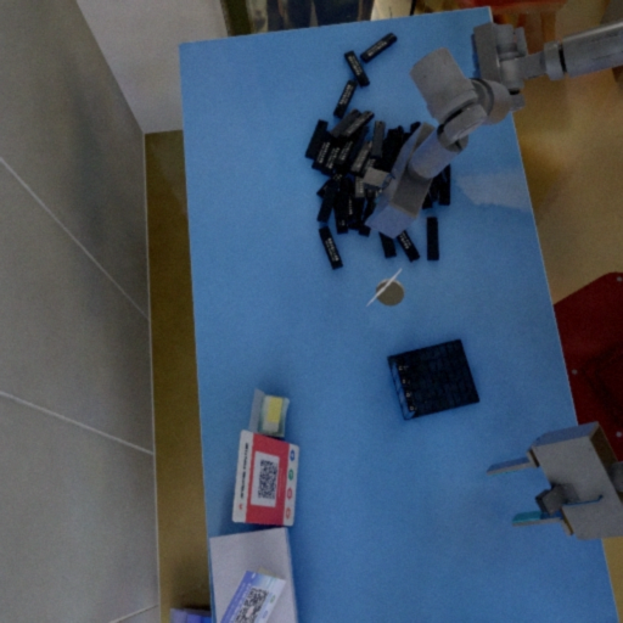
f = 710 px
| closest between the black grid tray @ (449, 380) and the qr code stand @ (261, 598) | the qr code stand |
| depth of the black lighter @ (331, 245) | 48.4 inches |
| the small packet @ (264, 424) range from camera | 44.4 inches |
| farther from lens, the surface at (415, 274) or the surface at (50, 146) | the surface at (50, 146) |
